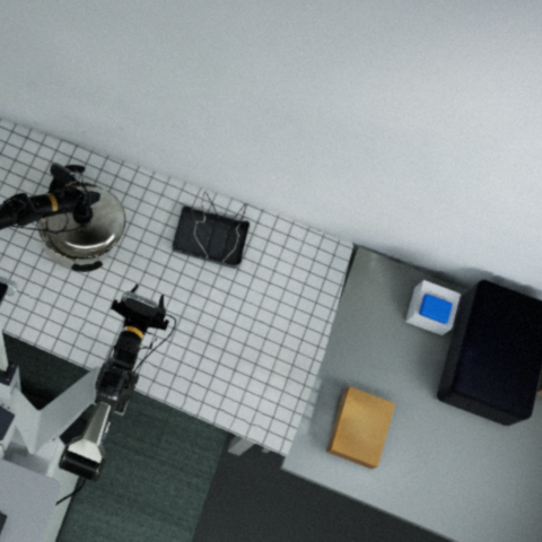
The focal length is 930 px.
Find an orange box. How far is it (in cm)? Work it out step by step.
Pixel: (357, 439)
Opposite edges: (351, 461), (371, 394)
Size in the image = √((371 - 351)² + (461 - 394)²) = 70 px
Actual size ≈ 18.7 cm
Depth = focal length × actual size / size in the image = 930 × 18.7 / 70 = 248.4 cm
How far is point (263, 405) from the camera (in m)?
2.503
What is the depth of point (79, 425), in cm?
300.5
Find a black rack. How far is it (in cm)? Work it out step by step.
Pixel: (193, 224)
Opposite edges: (179, 219), (245, 238)
Size in the image = √((245 - 179)² + (238 - 219)²) = 69 px
Actual size ≈ 19.7 cm
Depth = focal length × actual size / size in the image = 930 × 19.7 / 69 = 265.5 cm
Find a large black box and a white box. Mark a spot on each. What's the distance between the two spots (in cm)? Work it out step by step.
Large black box: pixel (489, 358), depth ≈ 245.1 cm
White box: pixel (435, 328), depth ≈ 257.8 cm
Offset in the image plane ≈ 12.6 cm
Depth offset = 257.8 - 245.1 = 12.7 cm
Straight-line distance = √(offset in the image plane² + depth offset²) = √(12.6² + 12.7²) = 17.9 cm
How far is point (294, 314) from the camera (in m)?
2.595
